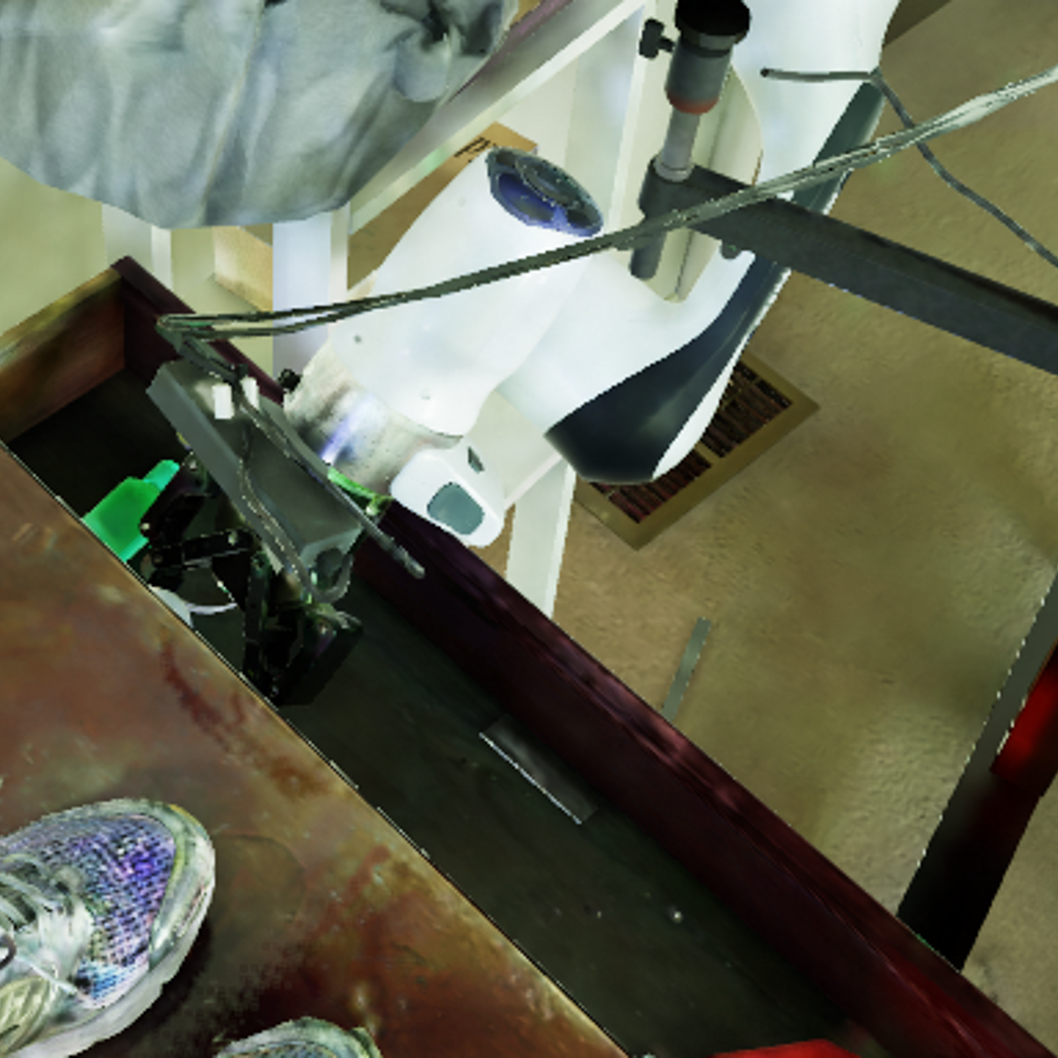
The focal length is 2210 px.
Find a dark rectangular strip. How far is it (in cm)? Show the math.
Pixel: (533, 759)
Edges: (493, 723), (592, 812)
Span in the image = √((592 − 493)² + (812 − 723)²) = 133 px
Physical span ≈ 7.6 cm
Depth = focal length × physical span ÷ span in the image = 2210 × 7.6 ÷ 133 = 126.3 cm
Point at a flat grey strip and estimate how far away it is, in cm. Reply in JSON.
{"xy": [706, 624], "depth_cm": 211.4}
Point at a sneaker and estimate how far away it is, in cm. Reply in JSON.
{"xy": [28, 973], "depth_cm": 93.9}
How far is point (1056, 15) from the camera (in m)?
2.689
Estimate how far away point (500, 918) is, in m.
1.188
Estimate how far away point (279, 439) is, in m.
1.087
